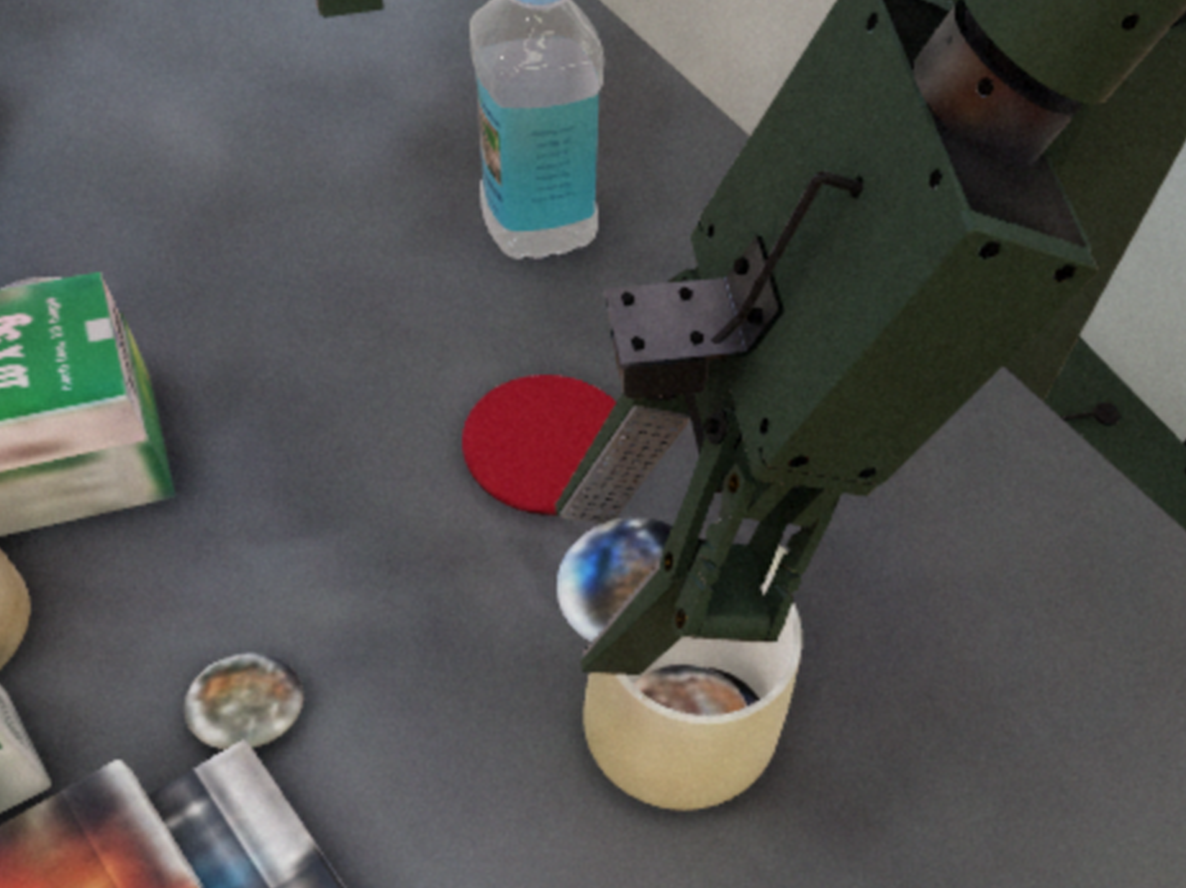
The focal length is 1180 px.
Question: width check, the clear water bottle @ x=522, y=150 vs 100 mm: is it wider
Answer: No.

